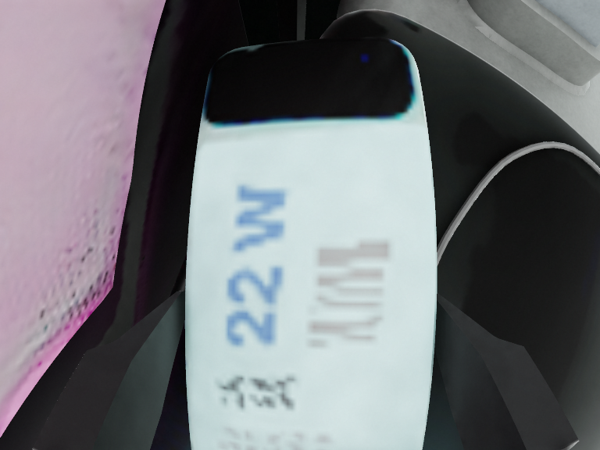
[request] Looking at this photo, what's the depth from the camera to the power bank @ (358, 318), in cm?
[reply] 7.1 centimetres
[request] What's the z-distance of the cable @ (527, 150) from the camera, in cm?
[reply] 12.3 centimetres
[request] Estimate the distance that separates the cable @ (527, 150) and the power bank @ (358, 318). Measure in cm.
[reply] 12.6 centimetres
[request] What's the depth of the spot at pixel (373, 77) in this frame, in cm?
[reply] 8.1 centimetres
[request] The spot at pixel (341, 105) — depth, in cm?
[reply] 8.1 centimetres
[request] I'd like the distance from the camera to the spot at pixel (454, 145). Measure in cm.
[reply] 12.7 centimetres
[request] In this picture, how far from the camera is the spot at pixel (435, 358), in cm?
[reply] 11.9 centimetres
